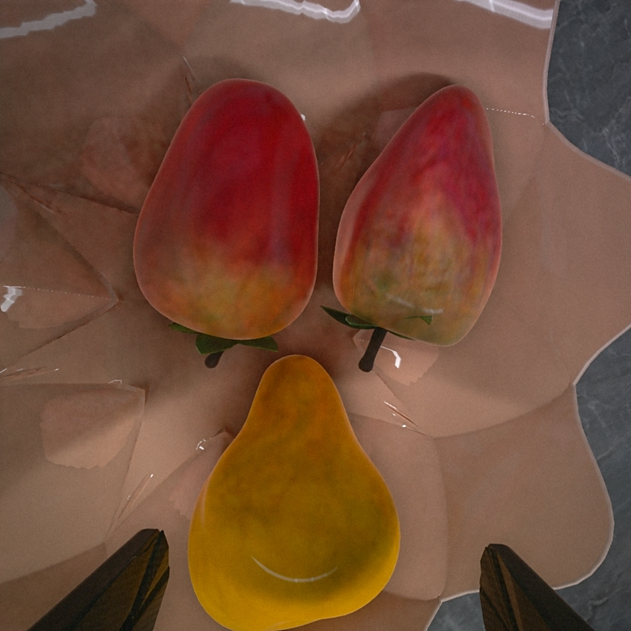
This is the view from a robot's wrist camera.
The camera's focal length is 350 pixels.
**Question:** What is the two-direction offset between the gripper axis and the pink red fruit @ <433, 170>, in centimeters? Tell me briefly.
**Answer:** Shift 2.6 centimeters to the right and 9.3 centimeters up.

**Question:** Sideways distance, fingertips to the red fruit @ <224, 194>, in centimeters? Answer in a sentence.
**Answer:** The off-center distance of the red fruit @ <224, 194> from the gripper centerline is 2.5 centimeters to the left.

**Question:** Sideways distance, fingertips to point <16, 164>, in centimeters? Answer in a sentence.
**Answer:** The off-center distance of point <16, 164> from the gripper centerline is 9.4 centimeters to the left.

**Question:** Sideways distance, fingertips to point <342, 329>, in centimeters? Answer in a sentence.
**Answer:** The off-center distance of point <342, 329> from the gripper centerline is 0.7 centimeters to the right.

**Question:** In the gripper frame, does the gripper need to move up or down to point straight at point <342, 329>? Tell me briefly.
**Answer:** The gripper should go up.

